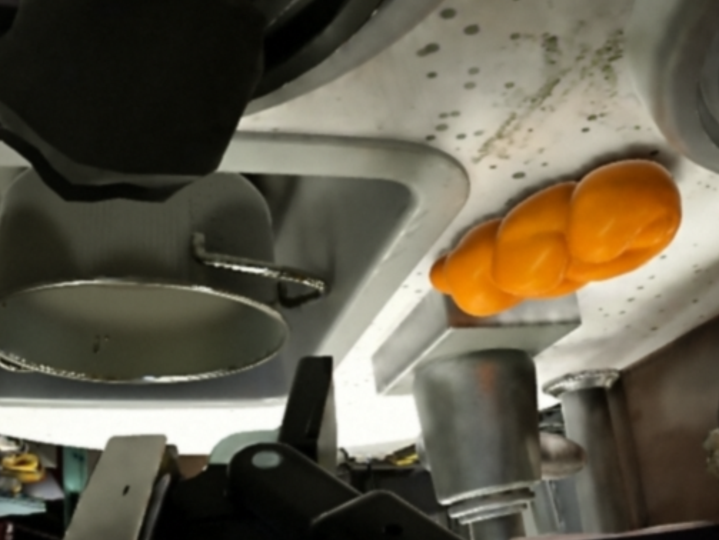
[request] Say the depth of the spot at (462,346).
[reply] Around 0.26 metres.
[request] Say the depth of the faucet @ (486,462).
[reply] Around 0.25 metres.
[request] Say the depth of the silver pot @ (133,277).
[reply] Around 0.24 metres.
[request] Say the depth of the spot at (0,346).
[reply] Around 0.30 metres.
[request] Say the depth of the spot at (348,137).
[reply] Around 0.16 metres.
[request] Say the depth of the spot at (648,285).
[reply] Around 0.28 metres.
